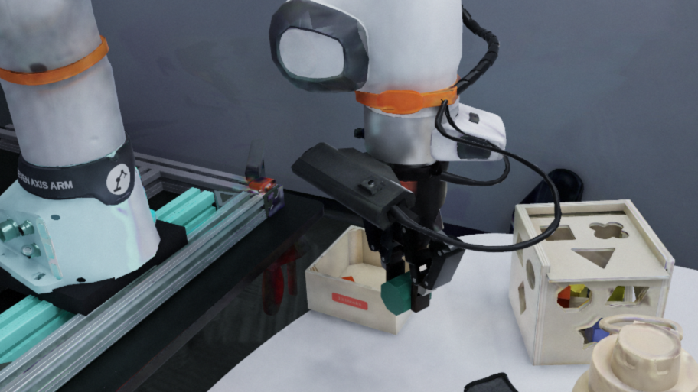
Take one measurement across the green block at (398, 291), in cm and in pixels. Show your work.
Actual size ≈ 3.7 cm
Endpoints: (392, 278), (407, 310)
Apparent size = sqrt((407 - 392)^2 + (310 - 278)^2) = 35 px
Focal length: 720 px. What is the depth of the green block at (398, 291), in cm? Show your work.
Depth = focal length * actual size / apparent size = 720 * 3.7 / 35 = 76.1 cm
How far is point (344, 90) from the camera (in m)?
0.650
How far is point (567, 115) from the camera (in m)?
2.066
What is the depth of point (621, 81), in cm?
194.8
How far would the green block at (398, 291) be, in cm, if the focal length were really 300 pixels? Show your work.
Depth = focal length * actual size / apparent size = 300 * 3.7 / 35 = 31.7 cm
